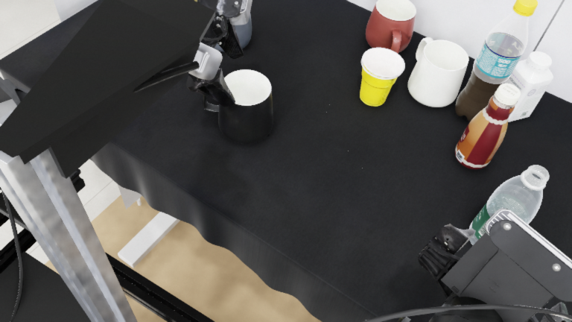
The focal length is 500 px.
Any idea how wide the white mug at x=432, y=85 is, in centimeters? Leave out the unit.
9
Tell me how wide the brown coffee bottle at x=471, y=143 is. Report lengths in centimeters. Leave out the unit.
5
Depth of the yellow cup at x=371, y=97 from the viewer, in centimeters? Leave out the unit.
90
